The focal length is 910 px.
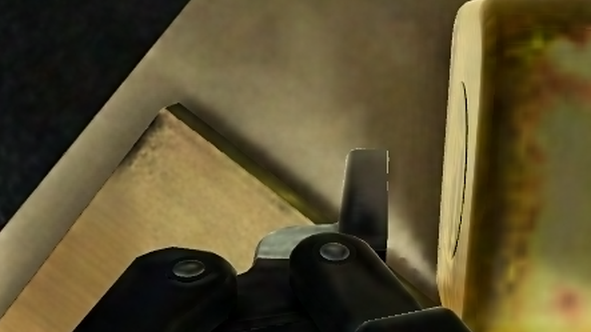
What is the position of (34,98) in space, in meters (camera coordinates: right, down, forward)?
(-0.324, -0.085, 1.166)

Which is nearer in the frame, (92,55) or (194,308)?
(194,308)

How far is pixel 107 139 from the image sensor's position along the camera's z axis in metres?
0.229

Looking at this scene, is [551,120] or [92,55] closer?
[551,120]

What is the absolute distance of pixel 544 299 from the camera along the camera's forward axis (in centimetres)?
15.4

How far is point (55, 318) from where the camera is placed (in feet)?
0.711

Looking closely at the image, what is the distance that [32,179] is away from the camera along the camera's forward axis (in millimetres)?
1182

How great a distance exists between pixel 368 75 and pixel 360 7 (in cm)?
1.6

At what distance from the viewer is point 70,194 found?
0.232 metres

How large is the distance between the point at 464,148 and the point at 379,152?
0.067 ft

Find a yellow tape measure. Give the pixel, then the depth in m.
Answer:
[551,232], 0.152 m

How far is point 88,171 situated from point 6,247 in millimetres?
29

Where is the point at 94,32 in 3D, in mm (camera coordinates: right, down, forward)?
(-247, -164, 1147)

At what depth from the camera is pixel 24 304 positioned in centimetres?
21.7

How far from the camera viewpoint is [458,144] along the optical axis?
0.181m

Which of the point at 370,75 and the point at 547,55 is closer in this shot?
the point at 547,55

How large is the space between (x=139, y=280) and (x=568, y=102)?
0.251 ft

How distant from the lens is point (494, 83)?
149 mm
